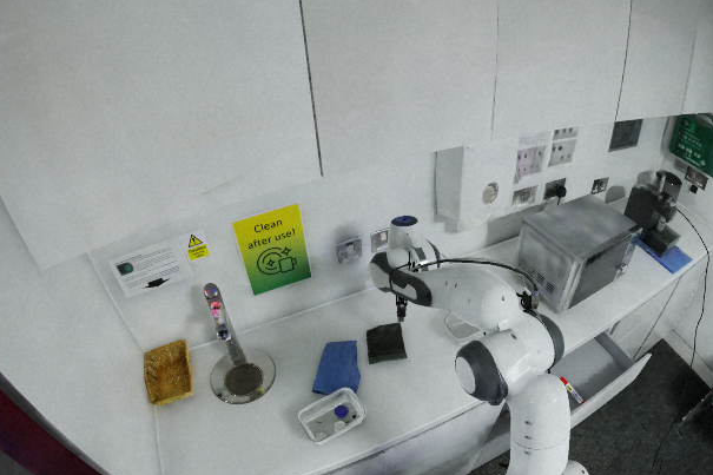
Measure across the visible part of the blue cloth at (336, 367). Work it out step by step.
Actual span ≈ 12.3 cm
Edges: (318, 367), (357, 367)
Span in pixels = 357 − 318 = 39 px
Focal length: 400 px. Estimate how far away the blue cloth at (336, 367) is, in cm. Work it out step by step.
Distance from the camera = focal length × actual span / span in pixels = 400 × 12.3 / 39 = 126.2 cm
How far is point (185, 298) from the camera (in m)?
1.200
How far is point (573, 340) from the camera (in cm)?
117.8
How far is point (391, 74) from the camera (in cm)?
71.3
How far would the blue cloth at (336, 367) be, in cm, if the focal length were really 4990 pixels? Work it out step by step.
Distance from the camera = focal length × actual span / span in pixels = 4990 × 12.3 / 39 = 1573.8 cm
